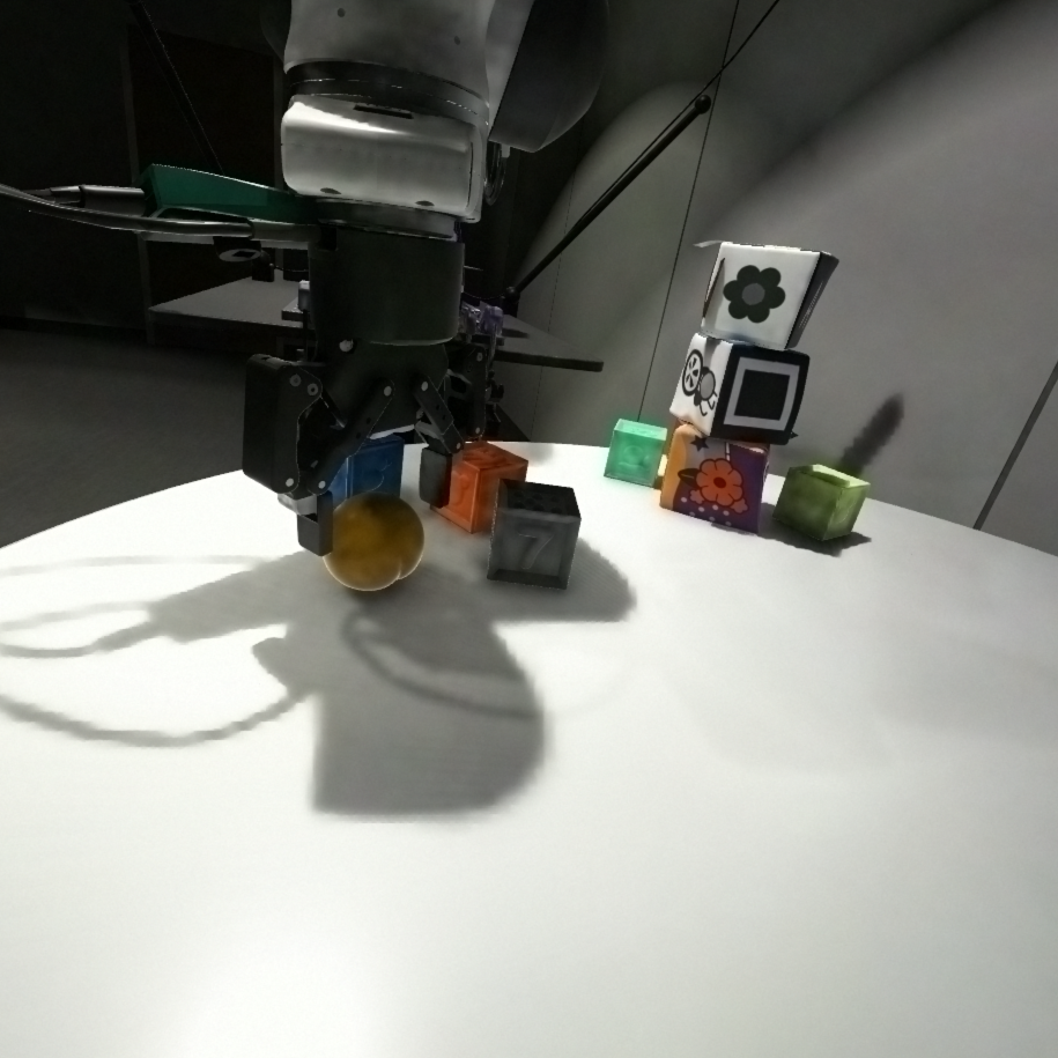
- Would you say the mint green cube at (629, 463) is wider than 0.04 meters? Reply YES or NO.
= YES
- For a two-finger grasp, how wide is the light green cube at (823, 513)? Use metres.
= 0.075
- Please compare the grey cube at (516, 545) and the mint green cube at (629, 463) and say which is nearer to the camera.
= grey cube
